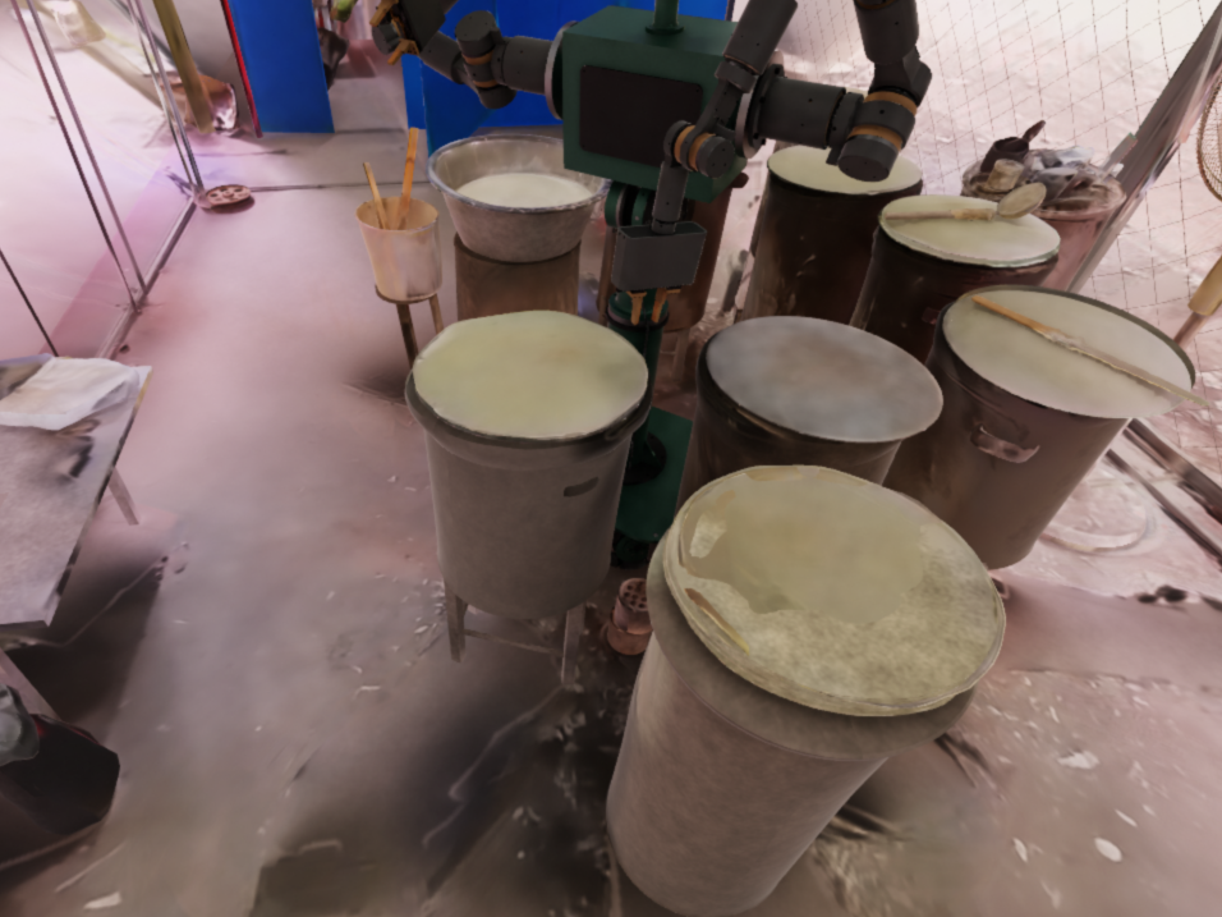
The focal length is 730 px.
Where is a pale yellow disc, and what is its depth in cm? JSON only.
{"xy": [536, 368], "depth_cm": 123.4}
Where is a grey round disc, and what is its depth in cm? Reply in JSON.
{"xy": [802, 368], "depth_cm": 125.5}
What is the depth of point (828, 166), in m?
1.979
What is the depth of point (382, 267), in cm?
218.8
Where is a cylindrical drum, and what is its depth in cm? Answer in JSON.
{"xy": [520, 509], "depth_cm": 124.6}
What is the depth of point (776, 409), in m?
1.175
